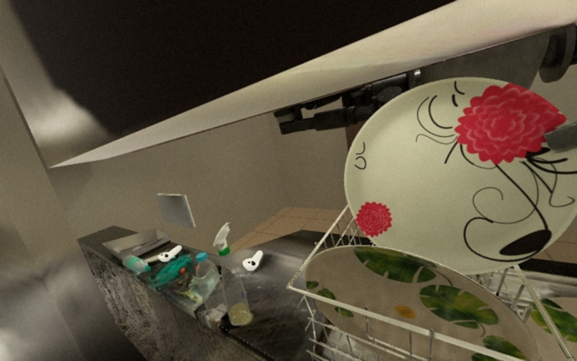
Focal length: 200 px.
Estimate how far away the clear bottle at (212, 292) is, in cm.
63.4
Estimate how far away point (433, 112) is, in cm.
32.9
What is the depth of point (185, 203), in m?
0.501
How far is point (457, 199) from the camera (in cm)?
32.9
